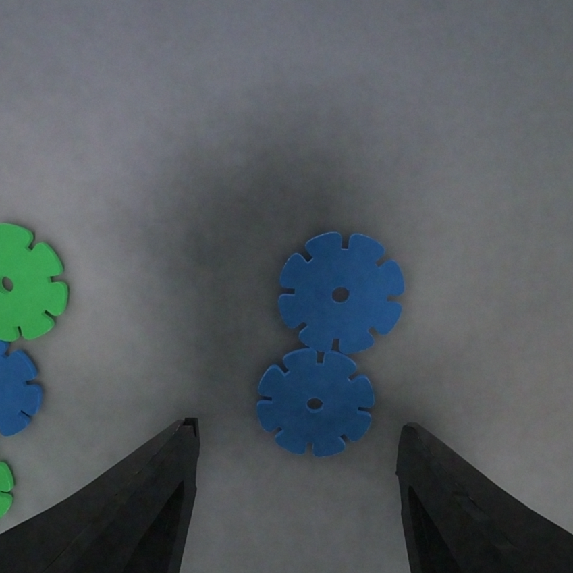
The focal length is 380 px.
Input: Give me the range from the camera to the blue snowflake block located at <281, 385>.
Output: 10.6 cm
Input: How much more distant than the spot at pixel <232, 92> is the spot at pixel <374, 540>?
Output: 2.7 cm
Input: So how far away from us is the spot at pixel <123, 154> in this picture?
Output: 9.6 cm
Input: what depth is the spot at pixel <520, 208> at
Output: 9.5 cm
